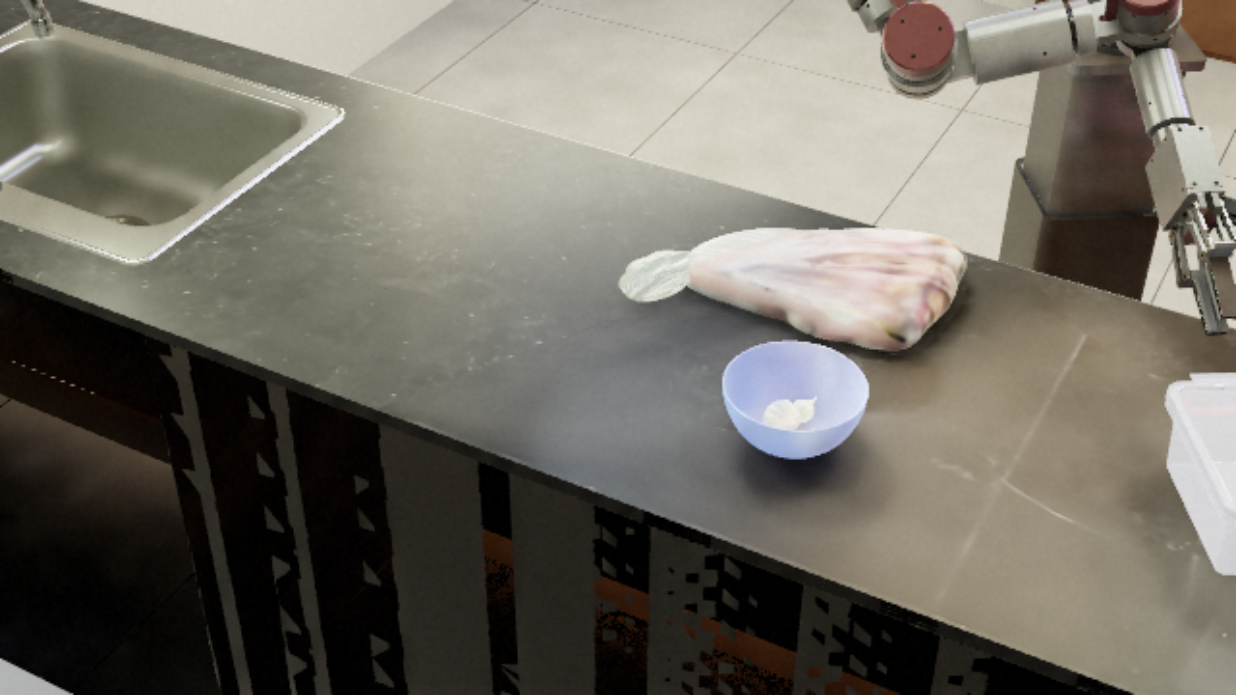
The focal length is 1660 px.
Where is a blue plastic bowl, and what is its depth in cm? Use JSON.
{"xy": [746, 377], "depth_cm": 177.3}
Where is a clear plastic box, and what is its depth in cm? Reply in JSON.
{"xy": [1204, 514], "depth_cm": 161.7}
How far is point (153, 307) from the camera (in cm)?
194.0
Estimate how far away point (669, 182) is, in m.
2.17
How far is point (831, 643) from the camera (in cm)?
163.8
